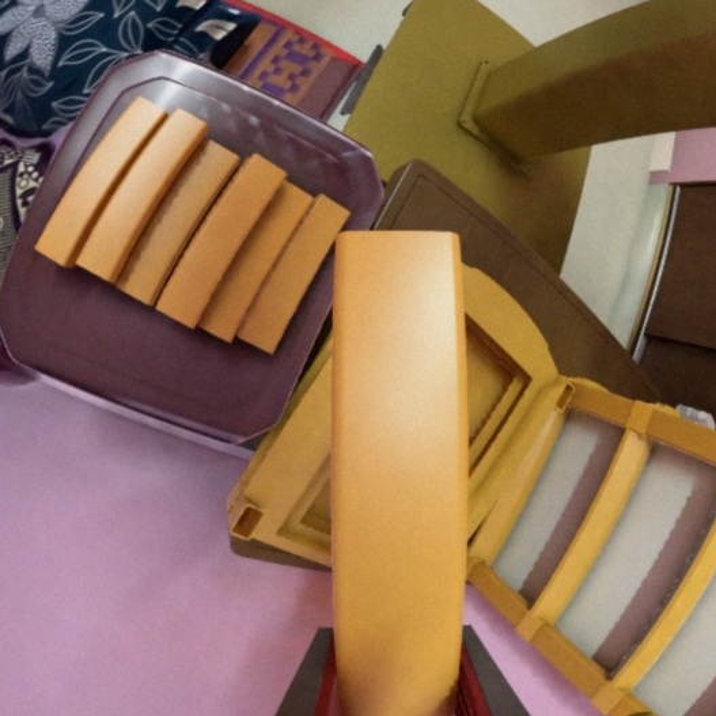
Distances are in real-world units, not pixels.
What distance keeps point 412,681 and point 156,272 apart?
29.8 cm

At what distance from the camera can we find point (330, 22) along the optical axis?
699 millimetres

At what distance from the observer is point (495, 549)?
49.1 centimetres

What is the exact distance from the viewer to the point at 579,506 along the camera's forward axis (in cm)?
41.0

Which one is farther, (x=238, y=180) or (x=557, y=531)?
(x=557, y=531)

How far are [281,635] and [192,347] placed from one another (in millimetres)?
290

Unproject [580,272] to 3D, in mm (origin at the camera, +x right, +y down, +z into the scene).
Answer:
(734, -300, 1119)

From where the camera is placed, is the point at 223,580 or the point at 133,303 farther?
the point at 223,580

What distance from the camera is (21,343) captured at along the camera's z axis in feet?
0.810

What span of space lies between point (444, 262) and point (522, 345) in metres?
0.355

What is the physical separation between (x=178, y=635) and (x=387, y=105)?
71.2 cm

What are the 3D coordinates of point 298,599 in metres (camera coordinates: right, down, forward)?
(-0.073, 0.276, 0.380)

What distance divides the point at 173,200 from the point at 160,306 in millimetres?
85

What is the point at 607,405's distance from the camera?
396 millimetres

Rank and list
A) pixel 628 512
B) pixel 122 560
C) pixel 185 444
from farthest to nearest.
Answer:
1. pixel 185 444
2. pixel 628 512
3. pixel 122 560

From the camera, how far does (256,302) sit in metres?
0.303

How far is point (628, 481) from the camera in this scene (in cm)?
34.8

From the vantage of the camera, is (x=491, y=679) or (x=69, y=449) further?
(x=69, y=449)

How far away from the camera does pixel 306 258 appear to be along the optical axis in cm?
31.0

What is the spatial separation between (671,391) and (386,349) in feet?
4.290

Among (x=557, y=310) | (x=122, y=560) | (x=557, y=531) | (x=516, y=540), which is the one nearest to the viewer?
(x=122, y=560)

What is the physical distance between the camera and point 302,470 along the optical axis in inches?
13.05

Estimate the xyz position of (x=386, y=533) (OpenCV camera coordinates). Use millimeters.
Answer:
(6, 40, 81)
